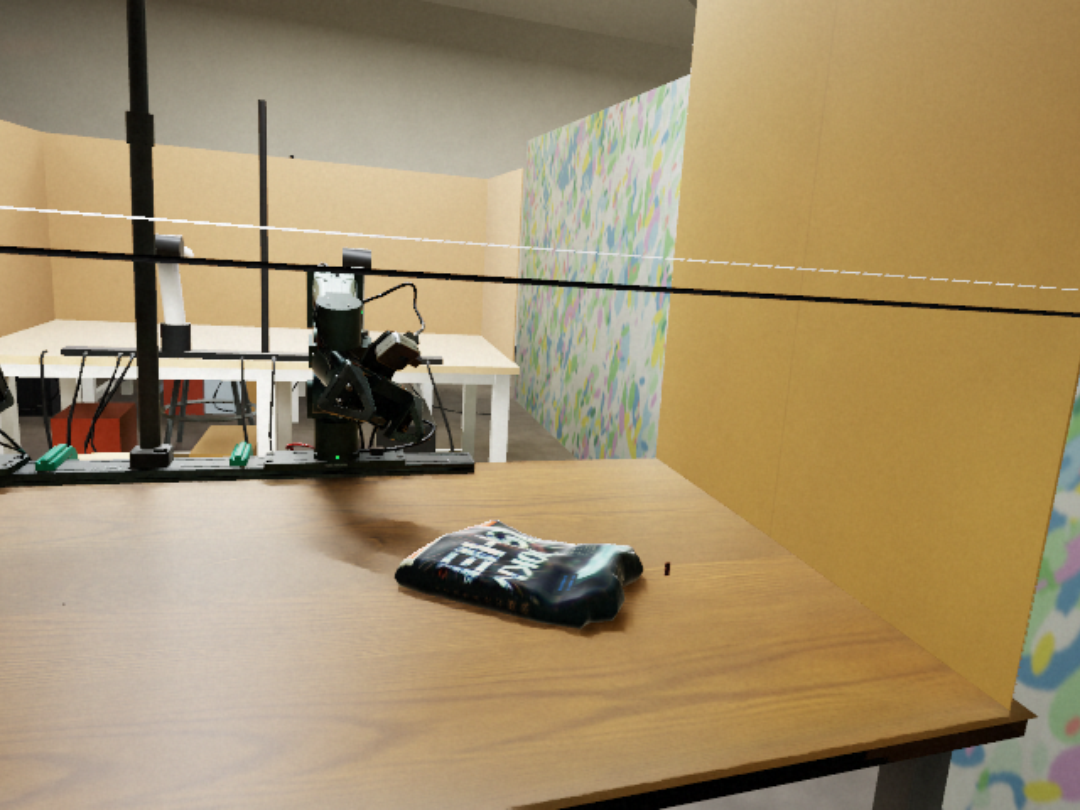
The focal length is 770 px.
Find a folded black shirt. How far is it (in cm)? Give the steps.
Pixel: (569, 579)
Endpoints: (417, 551), (624, 592)
Apparent size = √((624 - 417)² + (592 - 551)²) = 211 px
Real size ≈ 23.0 cm
Depth = focal length × real size / apparent size = 770 × 23.0 / 211 = 83.9 cm
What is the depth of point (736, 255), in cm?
113.9
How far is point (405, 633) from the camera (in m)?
0.731
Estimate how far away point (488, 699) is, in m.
0.638
